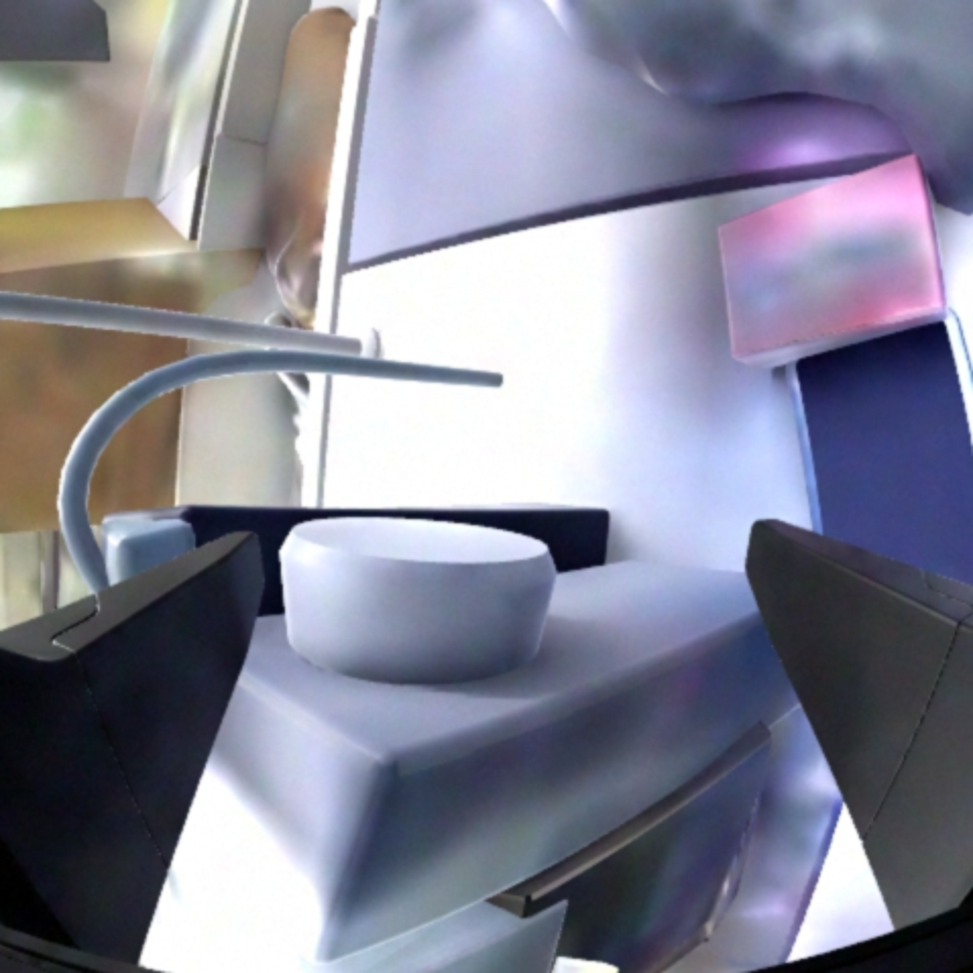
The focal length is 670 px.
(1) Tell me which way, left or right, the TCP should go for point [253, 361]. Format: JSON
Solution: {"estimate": "left"}
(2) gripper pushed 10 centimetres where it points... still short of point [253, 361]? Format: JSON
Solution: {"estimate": true}
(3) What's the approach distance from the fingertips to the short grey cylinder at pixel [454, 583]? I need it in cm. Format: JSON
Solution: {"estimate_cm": 2.1}
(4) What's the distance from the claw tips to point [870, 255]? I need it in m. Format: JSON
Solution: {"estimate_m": 0.183}
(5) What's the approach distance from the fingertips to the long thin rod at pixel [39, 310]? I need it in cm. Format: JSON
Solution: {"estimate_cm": 22.9}
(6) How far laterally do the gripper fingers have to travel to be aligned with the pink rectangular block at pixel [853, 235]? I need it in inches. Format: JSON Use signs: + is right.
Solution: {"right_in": 5.2}
